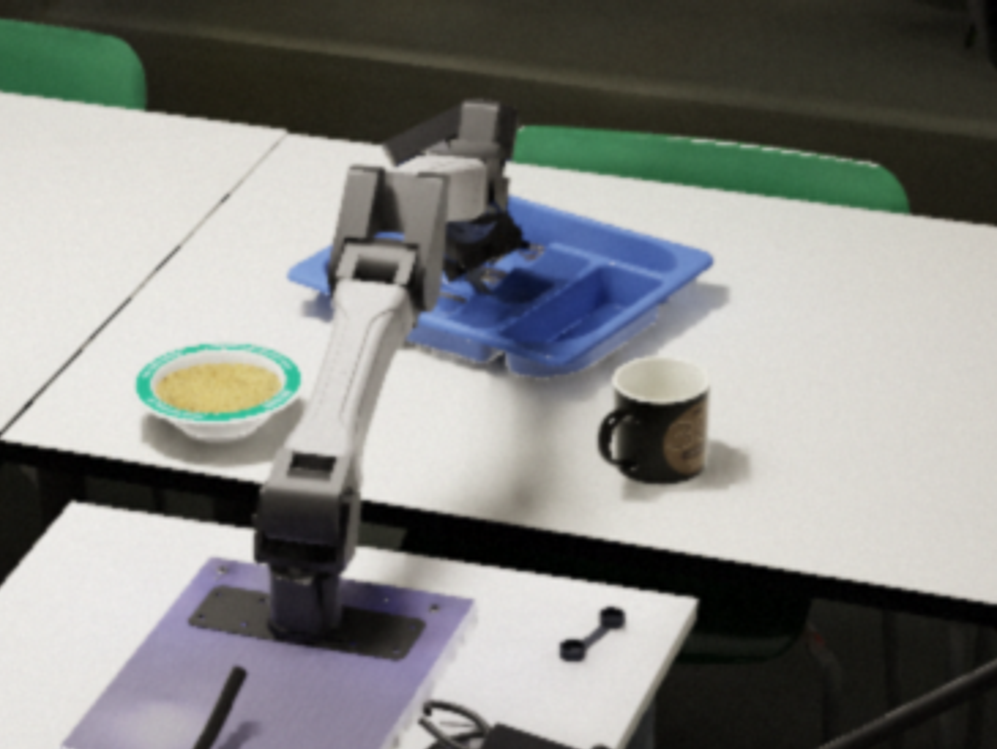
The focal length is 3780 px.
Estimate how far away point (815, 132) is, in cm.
509.1
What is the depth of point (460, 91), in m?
5.271
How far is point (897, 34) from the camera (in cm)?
529.9
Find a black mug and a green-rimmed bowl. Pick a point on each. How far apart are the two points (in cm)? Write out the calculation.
Black mug: at (665, 395), depth ≈ 358.0 cm
Green-rimmed bowl: at (189, 356), depth ≈ 369.4 cm
Offset in the image plane ≈ 45.6 cm
Depth offset = 369.4 - 358.0 = 11.4 cm
Distance = √(offset in the image plane² + depth offset²) = √(45.6² + 11.4²) = 47.0 cm
